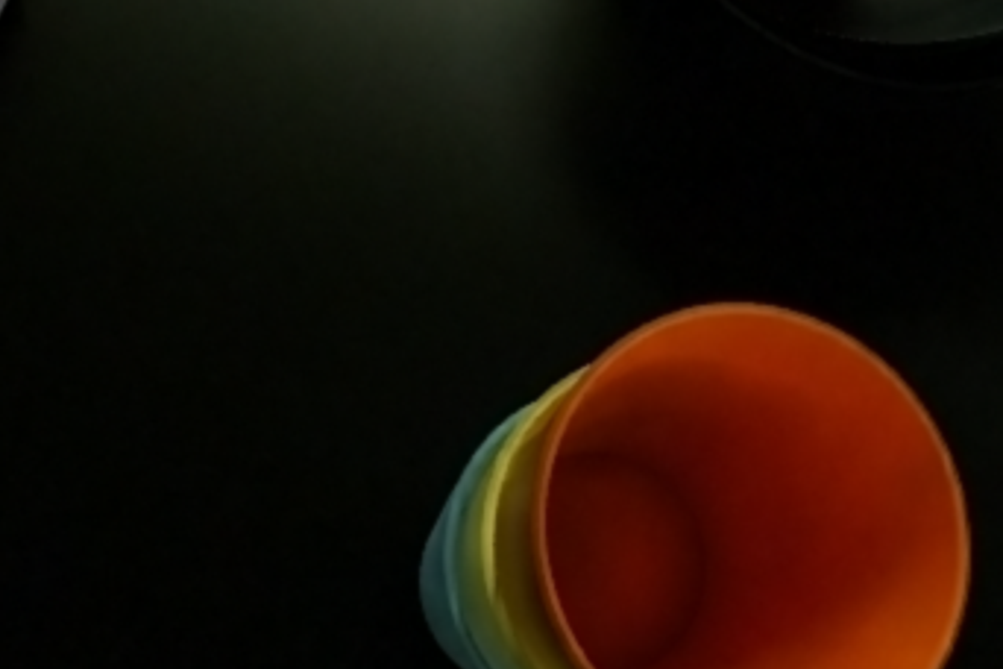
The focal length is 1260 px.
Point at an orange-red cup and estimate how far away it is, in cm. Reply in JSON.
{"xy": [725, 482], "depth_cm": 27.4}
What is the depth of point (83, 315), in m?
0.340
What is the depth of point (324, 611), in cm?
33.5
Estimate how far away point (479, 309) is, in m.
0.365
